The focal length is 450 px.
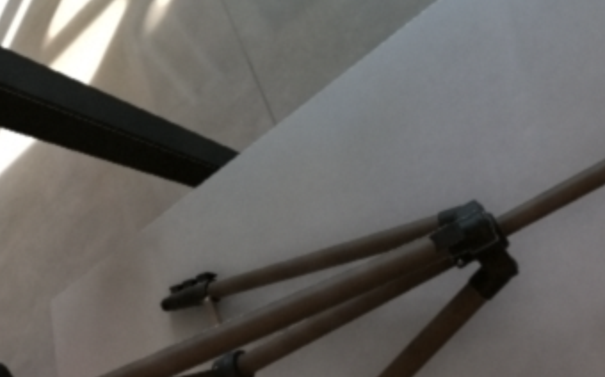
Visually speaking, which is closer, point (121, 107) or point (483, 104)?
point (483, 104)

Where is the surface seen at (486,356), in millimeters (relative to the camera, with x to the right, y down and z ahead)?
(148, 134, 346)

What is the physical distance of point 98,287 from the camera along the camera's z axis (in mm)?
642

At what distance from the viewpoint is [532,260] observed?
0.343 metres

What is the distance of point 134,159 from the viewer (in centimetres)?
67.0

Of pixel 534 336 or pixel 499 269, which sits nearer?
pixel 499 269

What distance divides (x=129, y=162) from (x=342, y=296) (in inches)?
18.90

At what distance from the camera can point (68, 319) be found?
0.661m

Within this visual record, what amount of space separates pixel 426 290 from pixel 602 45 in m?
0.254

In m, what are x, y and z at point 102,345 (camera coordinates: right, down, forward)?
(-0.247, 0.199, 0.608)

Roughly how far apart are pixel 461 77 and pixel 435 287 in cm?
19.7

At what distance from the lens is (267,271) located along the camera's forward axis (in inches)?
17.48

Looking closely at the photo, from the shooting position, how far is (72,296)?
2.197 ft

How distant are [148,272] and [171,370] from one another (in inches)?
12.50

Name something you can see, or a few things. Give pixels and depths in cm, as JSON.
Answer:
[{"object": "tripod", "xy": [408, 265], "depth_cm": 28.5}]

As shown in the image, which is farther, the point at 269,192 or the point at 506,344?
the point at 269,192

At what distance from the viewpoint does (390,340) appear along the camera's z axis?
394mm

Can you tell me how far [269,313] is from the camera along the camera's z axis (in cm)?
29.2
